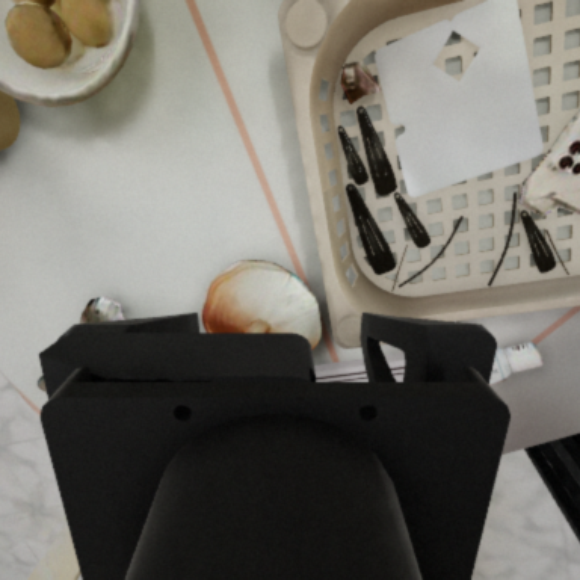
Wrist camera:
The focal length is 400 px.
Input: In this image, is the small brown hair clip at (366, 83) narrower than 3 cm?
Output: yep
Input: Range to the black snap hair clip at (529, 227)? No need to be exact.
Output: 23 cm
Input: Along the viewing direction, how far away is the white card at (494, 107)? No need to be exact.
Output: 21 cm
